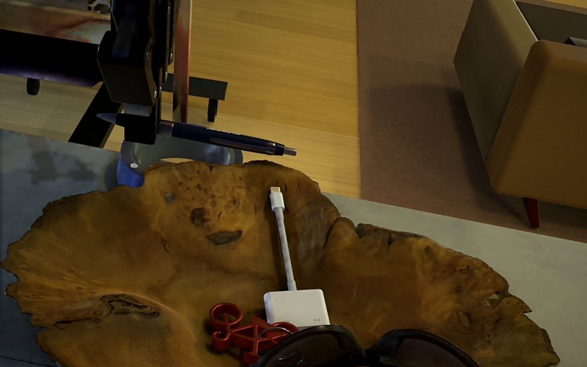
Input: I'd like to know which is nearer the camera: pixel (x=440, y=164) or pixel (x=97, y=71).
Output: pixel (x=97, y=71)
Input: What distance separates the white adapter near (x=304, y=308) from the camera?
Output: about 40.7 centimetres
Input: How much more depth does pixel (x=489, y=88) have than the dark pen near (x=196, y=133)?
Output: about 158.0 centimetres
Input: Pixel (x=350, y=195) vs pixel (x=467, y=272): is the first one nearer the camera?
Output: no
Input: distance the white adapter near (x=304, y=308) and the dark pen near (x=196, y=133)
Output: about 14.9 centimetres
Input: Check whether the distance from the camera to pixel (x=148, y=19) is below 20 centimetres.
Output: no
